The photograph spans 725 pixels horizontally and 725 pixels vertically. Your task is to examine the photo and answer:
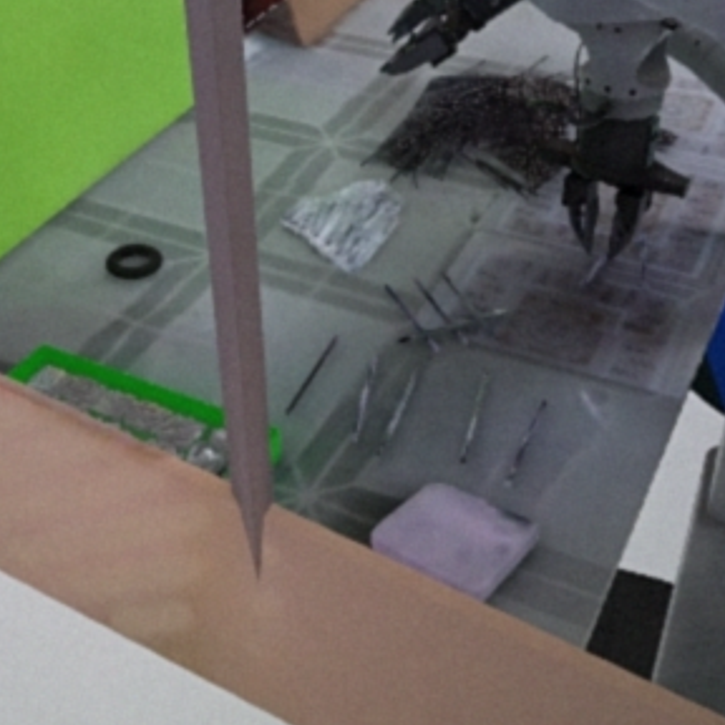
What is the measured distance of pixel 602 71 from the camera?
3.408ft

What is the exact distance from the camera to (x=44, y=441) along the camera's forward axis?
0.82 metres

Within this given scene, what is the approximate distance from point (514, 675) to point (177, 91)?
0.98m

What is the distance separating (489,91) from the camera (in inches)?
56.12

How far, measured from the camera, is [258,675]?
79.6 centimetres

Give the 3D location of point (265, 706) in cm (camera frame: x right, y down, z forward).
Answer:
(-6.6, 23.1, 80.3)

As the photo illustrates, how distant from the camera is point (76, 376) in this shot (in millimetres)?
1062

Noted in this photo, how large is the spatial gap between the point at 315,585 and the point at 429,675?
8.8cm

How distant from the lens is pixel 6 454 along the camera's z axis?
847 mm

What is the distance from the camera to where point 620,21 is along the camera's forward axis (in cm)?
95.8

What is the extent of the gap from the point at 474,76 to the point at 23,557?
90.4 centimetres

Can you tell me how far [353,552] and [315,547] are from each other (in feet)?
0.08

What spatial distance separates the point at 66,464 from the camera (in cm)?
81.8

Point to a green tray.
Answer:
(167, 399)

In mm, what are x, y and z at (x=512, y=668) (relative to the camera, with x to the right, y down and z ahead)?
(86, 175, 687)
